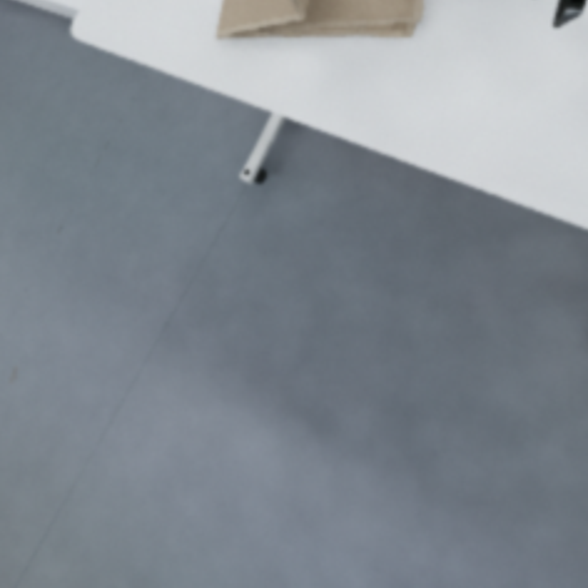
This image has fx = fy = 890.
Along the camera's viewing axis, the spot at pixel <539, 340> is 209cm out.
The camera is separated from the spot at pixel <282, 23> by 155cm.
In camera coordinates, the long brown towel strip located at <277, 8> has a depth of 156cm.
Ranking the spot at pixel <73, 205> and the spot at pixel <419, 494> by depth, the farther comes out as the spot at pixel <73, 205>.
